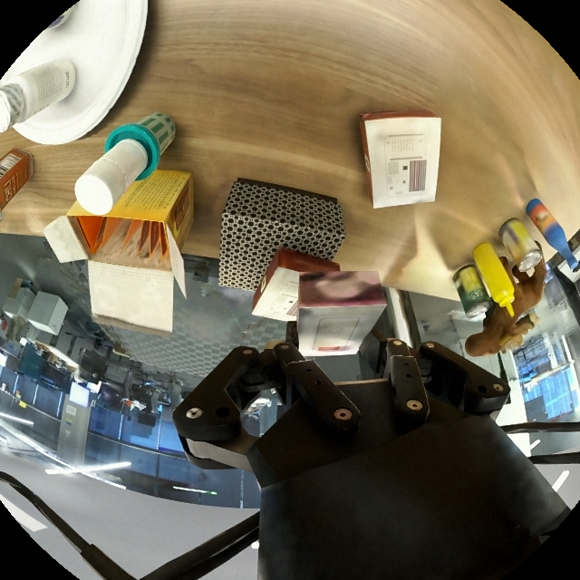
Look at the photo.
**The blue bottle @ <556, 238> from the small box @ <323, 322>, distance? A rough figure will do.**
That's roughly 33 centimetres.

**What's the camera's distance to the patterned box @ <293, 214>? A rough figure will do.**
It's about 21 centimetres away.

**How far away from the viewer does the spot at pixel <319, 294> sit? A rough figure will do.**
It's 13 centimetres away.

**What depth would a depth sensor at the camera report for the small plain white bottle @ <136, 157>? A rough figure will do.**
The small plain white bottle @ <136, 157> sits about 13 centimetres away.

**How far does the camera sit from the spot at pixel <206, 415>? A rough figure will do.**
Somewhere near 7 centimetres.

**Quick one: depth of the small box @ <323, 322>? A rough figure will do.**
13 centimetres from the camera.

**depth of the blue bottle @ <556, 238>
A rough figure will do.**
Roughly 17 centimetres from the viewpoint.

